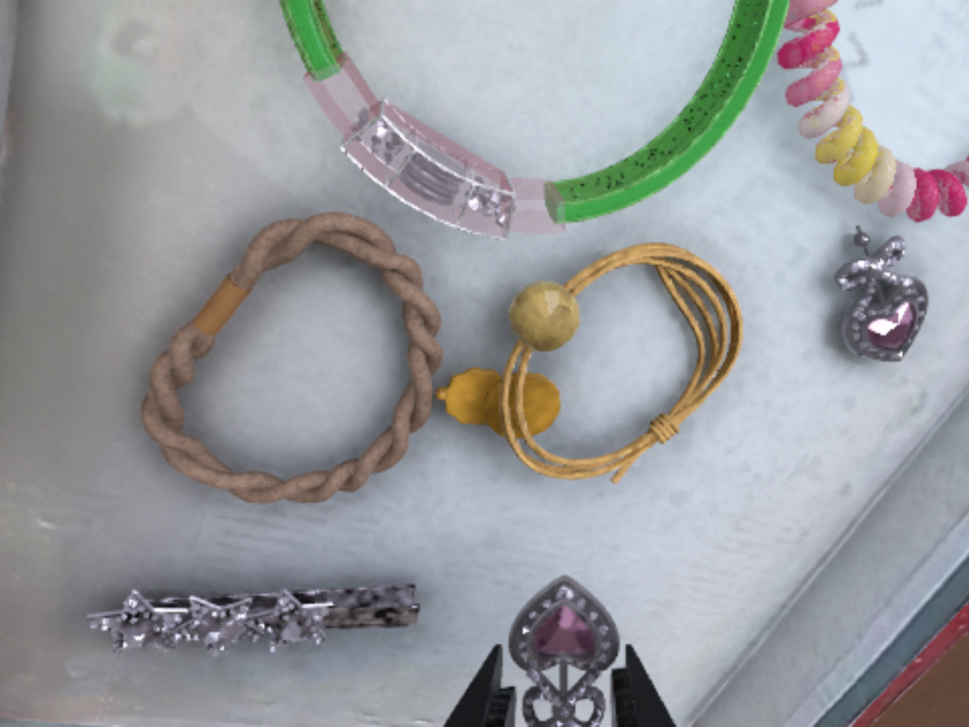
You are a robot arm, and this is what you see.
will need to grip the brown braided hair tie located at x=166, y=425, how wide is it
[A] 4.7 cm
[B] 8.6 cm
A
Set the gripper width for the yellow hair tie located at x=533, y=320: how wide is it?
[A] 17.4 cm
[B] 5.5 cm
[C] 3.1 cm
[D] 9.8 cm
B
The green bangle located at x=529, y=202 and the brown braided hair tie located at x=166, y=425: distance?
[A] 3.6 cm
[B] 8.0 cm
B
How far is the silver star hair clip located at x=271, y=612 to the silver heart jewelry located at x=590, y=639?
[A] 7.5 cm
[B] 16.4 cm
A
The silver star hair clip located at x=271, y=612 and the pink yellow spiral hair tie located at x=893, y=188: which one is nearer to the camera?
[A] the silver star hair clip
[B] the pink yellow spiral hair tie
B
